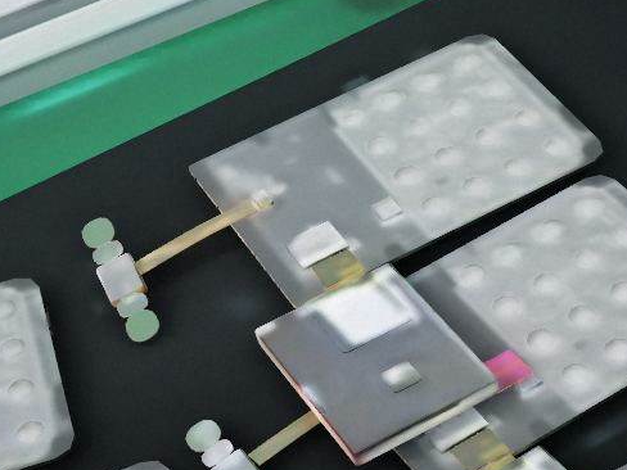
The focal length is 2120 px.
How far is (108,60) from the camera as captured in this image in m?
0.605

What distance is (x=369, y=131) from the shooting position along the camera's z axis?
20.19 inches

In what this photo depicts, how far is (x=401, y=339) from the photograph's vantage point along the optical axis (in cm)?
46.0

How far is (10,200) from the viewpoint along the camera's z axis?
0.520m

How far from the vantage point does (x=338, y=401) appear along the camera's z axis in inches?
17.68

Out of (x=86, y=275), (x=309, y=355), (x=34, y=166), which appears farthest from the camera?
(x=34, y=166)

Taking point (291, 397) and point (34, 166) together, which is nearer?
point (291, 397)

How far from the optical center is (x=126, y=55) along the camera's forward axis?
0.606 metres

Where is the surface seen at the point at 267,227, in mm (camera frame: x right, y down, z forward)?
(-11, -2, 494)

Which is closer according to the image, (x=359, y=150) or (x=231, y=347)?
(x=231, y=347)

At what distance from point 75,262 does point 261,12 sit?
0.450 ft

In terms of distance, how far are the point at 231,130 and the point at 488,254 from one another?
0.268 ft

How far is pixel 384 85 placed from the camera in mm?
524

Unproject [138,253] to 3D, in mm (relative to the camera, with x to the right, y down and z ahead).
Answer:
(-41, 4, 501)

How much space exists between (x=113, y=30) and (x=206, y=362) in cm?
15.6

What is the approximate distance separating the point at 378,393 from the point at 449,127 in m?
0.087

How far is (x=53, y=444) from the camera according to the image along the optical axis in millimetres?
458

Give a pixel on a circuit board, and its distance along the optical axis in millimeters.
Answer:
(438, 165), 501 millimeters
